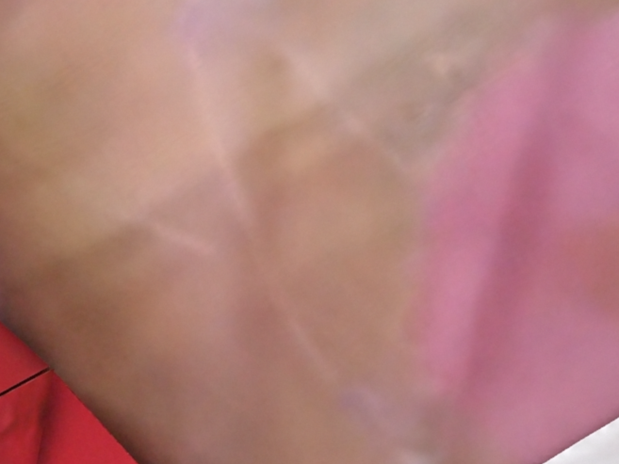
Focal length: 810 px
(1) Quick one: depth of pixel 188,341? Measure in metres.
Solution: approx. 0.173 metres
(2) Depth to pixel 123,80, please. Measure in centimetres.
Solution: approx. 17.1 centimetres
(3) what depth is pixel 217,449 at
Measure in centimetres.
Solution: approx. 17.4 centimetres
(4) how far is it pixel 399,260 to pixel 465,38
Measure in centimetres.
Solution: approx. 4.7 centimetres
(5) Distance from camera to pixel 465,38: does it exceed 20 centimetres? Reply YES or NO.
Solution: NO
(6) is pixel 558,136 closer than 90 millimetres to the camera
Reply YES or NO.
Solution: NO
